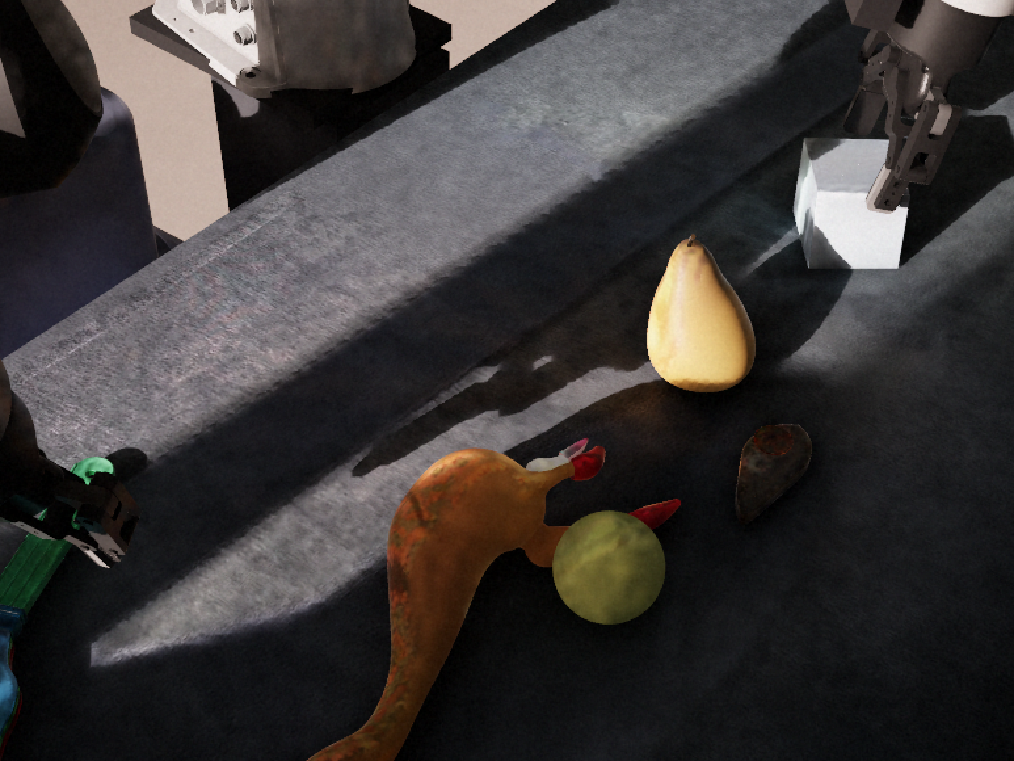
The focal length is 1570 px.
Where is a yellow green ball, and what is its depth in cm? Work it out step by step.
Pixel: (614, 549)
Edges: (608, 510), (608, 624)
Span in pixels = 624 - 510 = 114 px
Real span: about 6.5 cm
Depth = focal length * real span / span in pixels = 1570 * 6.5 / 114 = 89.5 cm
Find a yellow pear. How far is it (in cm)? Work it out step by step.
Pixel: (702, 344)
Edges: (662, 278), (730, 386)
Span in pixels = sqrt((730 - 662)^2 + (386 - 278)^2) = 128 px
Real span: about 8.6 cm
Depth = focal length * real span / span in pixels = 1570 * 8.6 / 128 = 105.5 cm
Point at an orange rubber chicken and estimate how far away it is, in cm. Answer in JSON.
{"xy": [442, 512], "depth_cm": 89.6}
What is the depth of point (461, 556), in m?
0.890
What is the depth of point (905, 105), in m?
1.073
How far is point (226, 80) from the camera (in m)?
1.267
